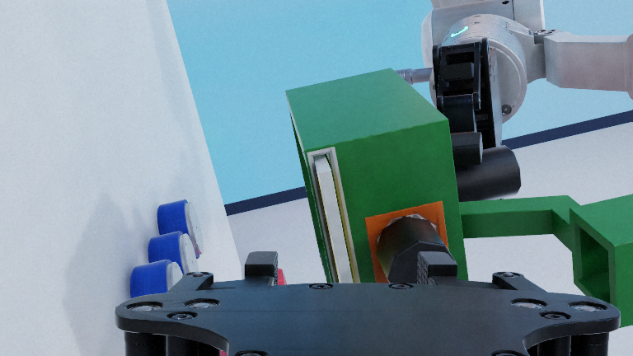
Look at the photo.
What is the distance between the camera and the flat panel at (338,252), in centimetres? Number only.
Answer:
23.3
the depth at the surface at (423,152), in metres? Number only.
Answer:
0.237
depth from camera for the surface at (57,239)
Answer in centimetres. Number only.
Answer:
28.1
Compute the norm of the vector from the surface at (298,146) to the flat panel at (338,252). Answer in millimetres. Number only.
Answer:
99
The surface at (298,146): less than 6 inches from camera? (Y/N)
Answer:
N
